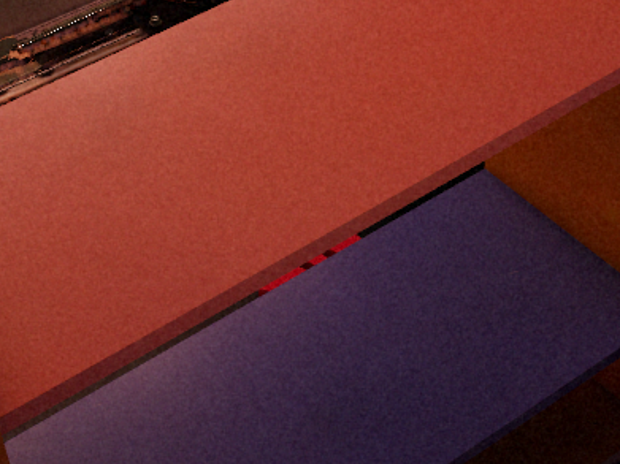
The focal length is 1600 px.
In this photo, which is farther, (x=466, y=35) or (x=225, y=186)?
(x=466, y=35)

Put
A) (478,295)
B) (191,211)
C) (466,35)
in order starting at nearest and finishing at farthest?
(191,211) < (466,35) < (478,295)

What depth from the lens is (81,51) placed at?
1621 millimetres

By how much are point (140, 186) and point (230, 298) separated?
3.64 inches

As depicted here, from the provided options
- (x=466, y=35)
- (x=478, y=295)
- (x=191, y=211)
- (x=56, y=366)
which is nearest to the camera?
(x=56, y=366)

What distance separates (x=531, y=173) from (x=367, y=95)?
12.64 inches

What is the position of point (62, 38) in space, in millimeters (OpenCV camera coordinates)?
(-244, -192, 1599)

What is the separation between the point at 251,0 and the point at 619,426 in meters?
0.470

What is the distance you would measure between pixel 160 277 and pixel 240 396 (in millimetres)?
296

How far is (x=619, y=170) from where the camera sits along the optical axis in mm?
1096

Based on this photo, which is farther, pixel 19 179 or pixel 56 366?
pixel 19 179

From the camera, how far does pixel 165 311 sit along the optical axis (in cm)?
78.9

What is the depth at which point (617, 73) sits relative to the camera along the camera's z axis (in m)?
0.908

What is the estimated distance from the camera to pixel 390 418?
106.7cm

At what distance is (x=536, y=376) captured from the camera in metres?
1.088

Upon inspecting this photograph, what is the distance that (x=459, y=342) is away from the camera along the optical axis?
1.112 meters

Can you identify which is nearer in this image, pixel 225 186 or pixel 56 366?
pixel 56 366

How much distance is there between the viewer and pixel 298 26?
94.8 cm

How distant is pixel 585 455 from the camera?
3.935 ft

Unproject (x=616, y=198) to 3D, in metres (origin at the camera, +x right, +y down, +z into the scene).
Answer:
(0.216, -0.023, 1.115)

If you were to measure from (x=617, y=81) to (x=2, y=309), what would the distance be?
1.213 ft

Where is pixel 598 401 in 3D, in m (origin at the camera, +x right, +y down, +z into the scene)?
(0.225, 0.133, 1.236)

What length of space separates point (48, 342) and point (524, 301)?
455mm
